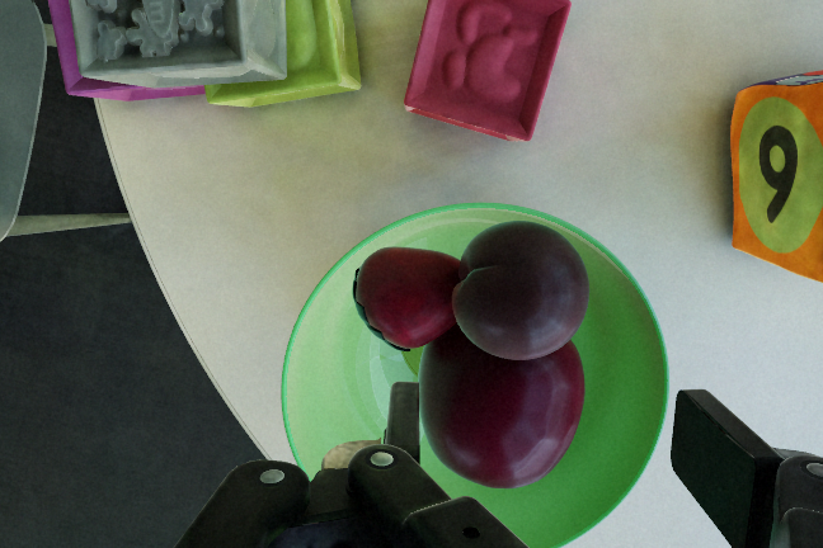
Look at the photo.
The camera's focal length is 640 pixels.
If I wanted my jaws lined up with the red fruit at [412, 279], how far would I slide sideways? Answer in a sentence. -> To be in line with the red fruit at [412, 279], the fingertips should slide 3.5 centimeters to the left.
How does the arm need to move the fingertips, in the gripper frame, to reach the spot at pixel [690, 521]? Answer in a sentence. -> Your fingertips get to the spot at pixel [690, 521] if you move the hand 11.8 centimeters to the right, 13.7 centimeters down and 16.4 centimeters forward.
Give the horizontal offset in the image from the fingertips to the spot at pixel [131, 62]. Answer in a sentence. -> The left/right displacement of the spot at pixel [131, 62] relative to the tool tip is 12.4 centimeters to the left.
Tell me the distance between the camera and the dark plum at [517, 268]. Answer in a sentence. -> The distance between the lens and the dark plum at [517, 268] is 22.6 centimeters.
To aim at the dark plum at [517, 268], must I shift up or down in what my camera sees? Answer in a sentence. -> For the fingers to point right at the dark plum at [517, 268], the wrist-cam view says move up.
I need the approach-axis distance from the fingertips to the red fruit at [412, 279]. Answer in a sentence. -> For the fingertips to be even with the red fruit at [412, 279], the arm must advance 10.1 centimeters.
